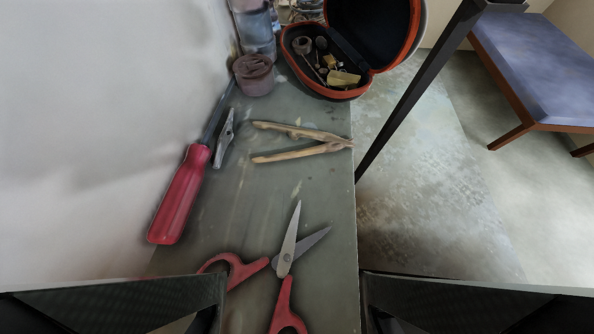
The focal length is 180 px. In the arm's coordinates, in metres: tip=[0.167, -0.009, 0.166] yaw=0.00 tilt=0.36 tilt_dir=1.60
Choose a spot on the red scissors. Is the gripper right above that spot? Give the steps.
Red scissors: pixel (281, 307)
Where the gripper would land: (295, 274)
Gap right in the image ≈ -0.010 m
Gap up in the image ≈ -0.021 m
Image right, in the arm's axes = (cos(yaw), sin(yaw)) = (cos(0.00), sin(0.00)) = (1.000, 0.000)
Image up, in the arm's axes = (-sin(yaw), cos(yaw)) = (0.000, 1.000)
Move = gap right × image right + gap up × image up = -0.010 × (1.000, 0.000) + (-0.021) × (0.000, 1.000) = (-0.010, -0.021) m
Target = tip + move = (0.167, -0.009) + (-0.010, -0.021) = (0.157, -0.030) m
Length of the move = √((-0.010)² + (-0.021)²) = 0.023 m
Lined up (within 0.02 m)? 0.023 ≥ 0.02, so no
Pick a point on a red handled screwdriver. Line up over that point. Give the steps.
Red handled screwdriver: pixel (169, 220)
Where the gripper would land: (295, 274)
Gap right in the image ≈ -0.105 m
Gap up in the image ≈ 0.040 m
Image right, in the arm's axes = (cos(yaw), sin(yaw)) = (cos(0.00), sin(0.00)) = (1.000, 0.000)
Image up, in the arm's axes = (-sin(yaw), cos(yaw)) = (0.000, 1.000)
Move = gap right × image right + gap up × image up = -0.105 × (1.000, 0.000) + 0.040 × (0.000, 1.000) = (-0.105, 0.040) m
Target = tip + move = (0.167, -0.009) + (-0.105, 0.040) = (0.062, 0.031) m
Length of the move = √((-0.105)² + 0.040²) = 0.112 m
Lined up before the move (within 0.02 m)? 0.112 ≥ 0.02, so no
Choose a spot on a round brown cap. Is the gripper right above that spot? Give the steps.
Round brown cap: pixel (259, 82)
Where the gripper would land: (295, 274)
Gap right in the image ≈ -0.049 m
Gap up in the image ≈ 0.218 m
Image right, in the arm's axes = (cos(yaw), sin(yaw)) = (cos(0.00), sin(0.00)) = (1.000, 0.000)
Image up, in the arm's axes = (-sin(yaw), cos(yaw)) = (0.000, 1.000)
Move = gap right × image right + gap up × image up = -0.049 × (1.000, 0.000) + 0.218 × (0.000, 1.000) = (-0.049, 0.218) m
Target = tip + move = (0.167, -0.009) + (-0.049, 0.218) = (0.118, 0.209) m
Length of the move = √((-0.049)² + 0.218²) = 0.223 m
Lined up (within 0.02 m)? 0.223 ≥ 0.02, so no
